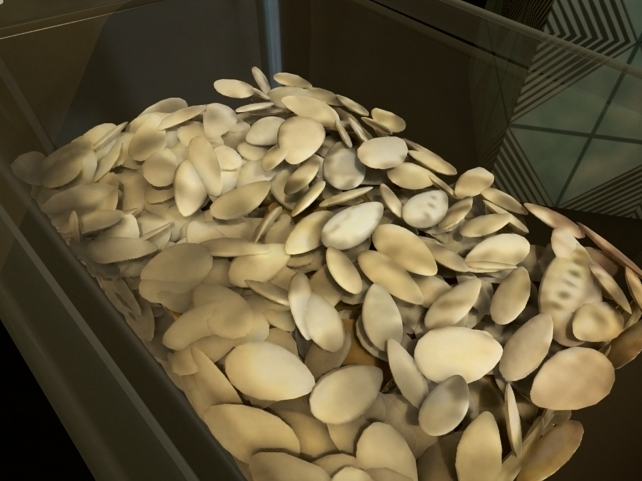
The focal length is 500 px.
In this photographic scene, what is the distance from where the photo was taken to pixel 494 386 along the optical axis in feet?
0.36

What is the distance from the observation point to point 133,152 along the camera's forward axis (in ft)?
0.47

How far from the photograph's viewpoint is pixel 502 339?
0.372 ft

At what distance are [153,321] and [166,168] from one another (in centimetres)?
4.5

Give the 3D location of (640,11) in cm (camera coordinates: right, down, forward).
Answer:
(9.0, -6.4, 14.0)

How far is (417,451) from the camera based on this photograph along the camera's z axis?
0.10 m

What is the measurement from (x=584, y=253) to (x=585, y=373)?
0.04 metres

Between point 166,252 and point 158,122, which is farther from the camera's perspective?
point 158,122

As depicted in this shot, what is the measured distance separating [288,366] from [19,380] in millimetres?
79

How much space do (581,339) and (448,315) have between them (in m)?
0.03

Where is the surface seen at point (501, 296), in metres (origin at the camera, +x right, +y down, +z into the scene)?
(0.042, 0.013, 0.116)

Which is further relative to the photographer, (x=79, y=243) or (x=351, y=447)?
(x=79, y=243)

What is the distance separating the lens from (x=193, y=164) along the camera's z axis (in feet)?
0.47

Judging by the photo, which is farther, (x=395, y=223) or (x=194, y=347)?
(x=395, y=223)

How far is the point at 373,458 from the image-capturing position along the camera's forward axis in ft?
0.29

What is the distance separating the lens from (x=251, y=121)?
170mm

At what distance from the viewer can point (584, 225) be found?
134 millimetres
